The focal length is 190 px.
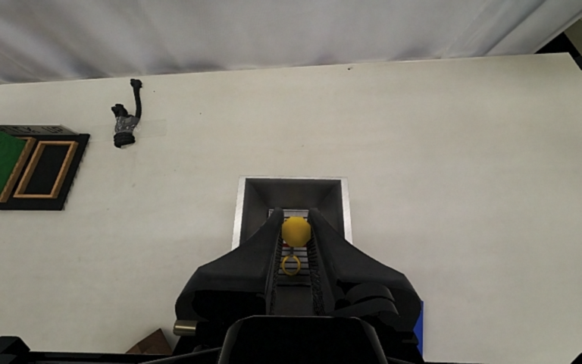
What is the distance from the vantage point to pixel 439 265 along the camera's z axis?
243 mm

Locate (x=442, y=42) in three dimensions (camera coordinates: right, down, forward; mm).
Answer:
(273, -250, 335)

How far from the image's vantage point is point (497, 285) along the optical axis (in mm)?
236

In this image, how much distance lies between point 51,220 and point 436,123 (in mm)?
598

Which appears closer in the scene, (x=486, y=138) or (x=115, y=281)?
(x=115, y=281)

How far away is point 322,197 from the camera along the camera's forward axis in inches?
7.77

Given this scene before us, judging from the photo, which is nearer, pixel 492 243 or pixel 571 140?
pixel 492 243

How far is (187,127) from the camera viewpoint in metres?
0.30

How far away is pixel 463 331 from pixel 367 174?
21.8cm

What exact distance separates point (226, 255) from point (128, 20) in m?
0.39

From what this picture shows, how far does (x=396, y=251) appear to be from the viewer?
0.814 ft

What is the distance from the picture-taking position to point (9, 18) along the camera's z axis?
25.6 centimetres

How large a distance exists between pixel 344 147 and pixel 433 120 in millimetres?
161

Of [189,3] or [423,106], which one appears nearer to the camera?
[189,3]

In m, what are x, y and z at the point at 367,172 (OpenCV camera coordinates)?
(0.115, -0.014, 0.282)

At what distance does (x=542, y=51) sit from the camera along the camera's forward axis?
1038mm

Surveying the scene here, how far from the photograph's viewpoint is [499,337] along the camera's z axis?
0.720 ft
